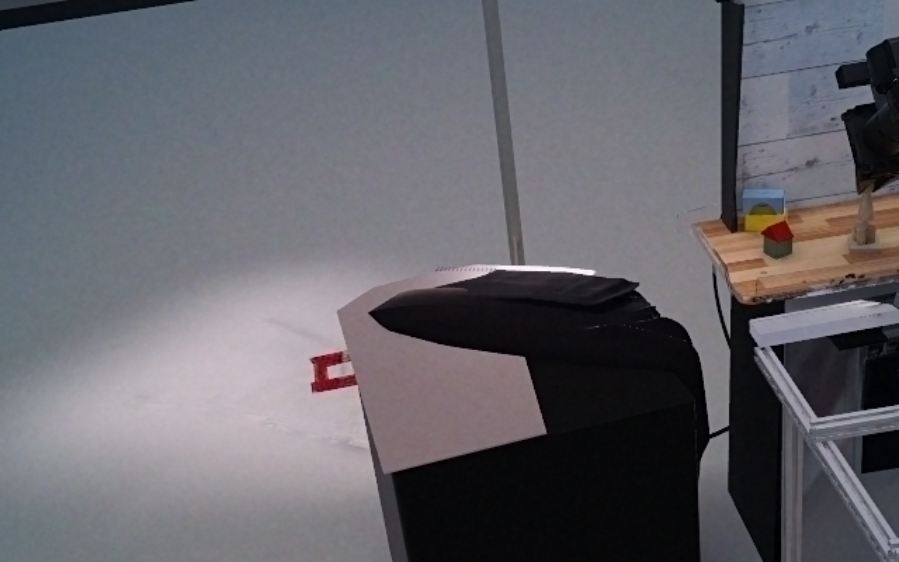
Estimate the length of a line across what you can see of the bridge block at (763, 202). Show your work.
Real size ≈ 6.3 cm
Endpoints: (741, 202), (785, 202)
Size in pixels = 785 - 741 = 44 px
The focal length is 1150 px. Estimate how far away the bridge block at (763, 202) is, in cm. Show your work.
Depth = focal length × real size / size in pixels = 1150 × 6.3 / 44 = 164.7 cm
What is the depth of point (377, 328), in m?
1.750
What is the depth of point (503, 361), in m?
1.619
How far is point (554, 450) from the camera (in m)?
1.469
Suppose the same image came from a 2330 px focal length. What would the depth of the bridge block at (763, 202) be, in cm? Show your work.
Depth = focal length × real size / size in pixels = 2330 × 6.3 / 44 = 333.6 cm
